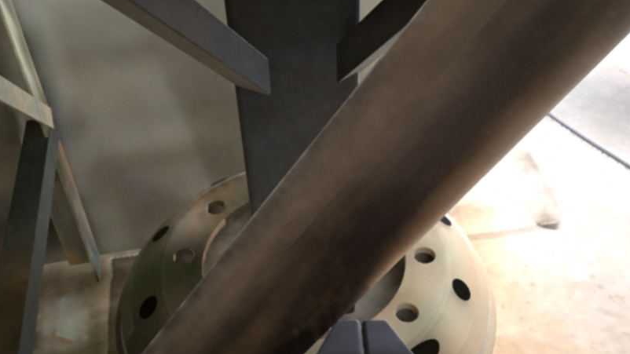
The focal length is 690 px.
Tell me how far it is between the surface at (72, 77) and the surface at (44, 13). Tell me briefly.
=> It comes to 11.2 cm.
Give me the range from the camera to the surface at (463, 296). Tell me briefly.
=> About 88.6 cm.
Say which is nearer to the lens: the surface at (44, 13) or the surface at (133, 155). Tell me briefly.
=> The surface at (44, 13) is the nearer one.
